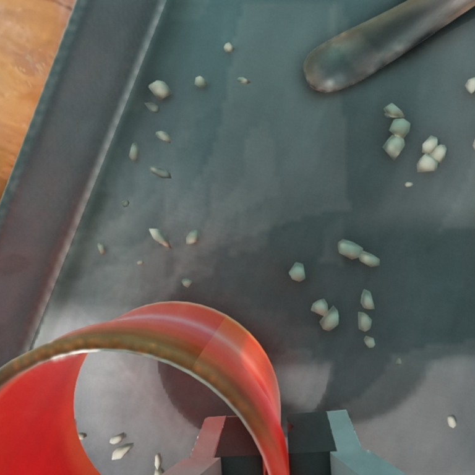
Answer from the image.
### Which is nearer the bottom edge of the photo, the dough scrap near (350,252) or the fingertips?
The fingertips

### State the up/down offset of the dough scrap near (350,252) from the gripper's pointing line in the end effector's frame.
4.5 centimeters up

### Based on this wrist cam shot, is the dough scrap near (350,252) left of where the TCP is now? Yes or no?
No

